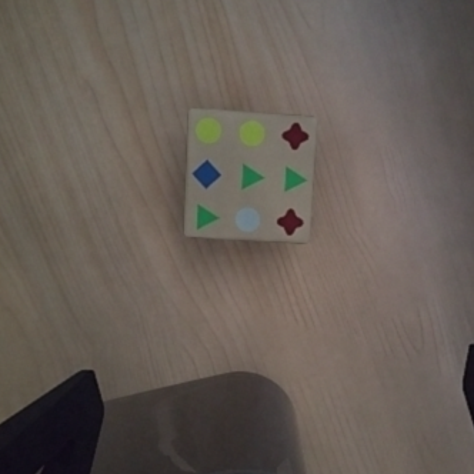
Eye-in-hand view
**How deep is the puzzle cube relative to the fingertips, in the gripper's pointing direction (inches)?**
~4 inches

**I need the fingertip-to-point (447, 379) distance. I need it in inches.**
~8 inches

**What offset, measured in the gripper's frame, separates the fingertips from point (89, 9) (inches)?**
4 inches left, then 3 inches up, then 7 inches forward

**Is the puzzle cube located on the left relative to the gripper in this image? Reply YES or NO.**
YES

